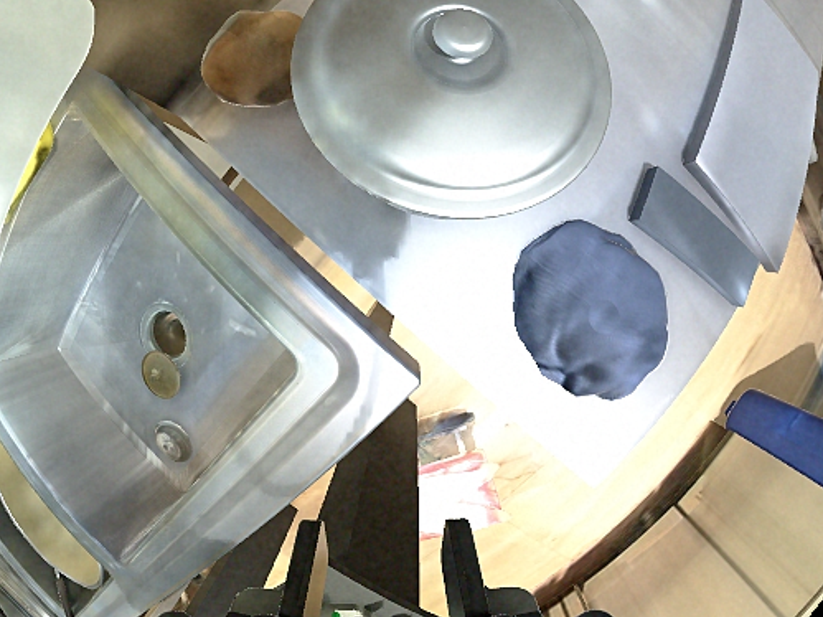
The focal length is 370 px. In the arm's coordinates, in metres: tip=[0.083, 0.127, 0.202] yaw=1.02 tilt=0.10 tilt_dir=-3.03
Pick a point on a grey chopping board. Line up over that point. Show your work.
Grey chopping board: pixel (726, 159)
Going straight down, the gripper lands at: (400, 369)
Error right in the image ≈ 0.293 m
Error up in the image ≈ 0.178 m
Image right, in the arm's axes = (cos(yaw), sin(yaw)) = (cos(1.02), sin(1.02)) = (0.523, 0.852)
Image up, in the arm's axes = (-sin(yaw), cos(yaw)) = (-0.852, 0.523)
Move = error right × image right + error up × image up = 0.293 × (0.523, 0.852) + 0.178 × (-0.852, 0.523) = (0.002, 0.343) m
Goal = tip + move = (0.083, 0.127) + (0.002, 0.343) = (0.085, 0.470) m
Length of the move = √(0.002² + 0.343²) = 0.343 m
Lined up before moving (within 0.02 m)? 0.343 ≥ 0.02, so no
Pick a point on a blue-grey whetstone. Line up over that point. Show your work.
Blue-grey whetstone: pixel (690, 233)
Going straight down, the gripper lands at: (400, 369)
Error right in the image ≈ 0.239 m
Error up in the image ≈ 0.108 m
Image right, in the arm's axes = (cos(yaw), sin(yaw)) = (cos(1.02), sin(1.02)) = (0.523, 0.852)
Image up, in the arm's axes = (-sin(yaw), cos(yaw)) = (-0.852, 0.523)
Move = error right × image right + error up × image up = 0.239 × (0.523, 0.852) + 0.108 × (-0.852, 0.523) = (0.033, 0.260) m
Goal = tip + move = (0.083, 0.127) + (0.033, 0.260) = (0.116, 0.387) m
Length of the move = √(0.033² + 0.260²) = 0.262 m
Lined up before moving (within 0.02 m)? 0.262 ≥ 0.02, so no
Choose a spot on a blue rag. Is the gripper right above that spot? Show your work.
Blue rag: pixel (591, 347)
Going straight down, the gripper lands at: (400, 369)
Error right in the image ≈ 0.147 m
Error up in the image ≈ 0.017 m
Image right, in the arm's axes = (cos(yaw), sin(yaw)) = (cos(1.02), sin(1.02)) = (0.523, 0.852)
Image up, in the arm's axes = (-sin(yaw), cos(yaw)) = (-0.852, 0.523)
Move = error right × image right + error up × image up = 0.147 × (0.523, 0.852) + 0.017 × (-0.852, 0.523) = (0.062, 0.134) m
Goal = tip + move = (0.083, 0.127) + (0.062, 0.134) = (0.145, 0.261) m
Length of the move = √(0.062² + 0.134²) = 0.148 m
Lined up (within 0.02 m)? 0.148 ≥ 0.02, so no
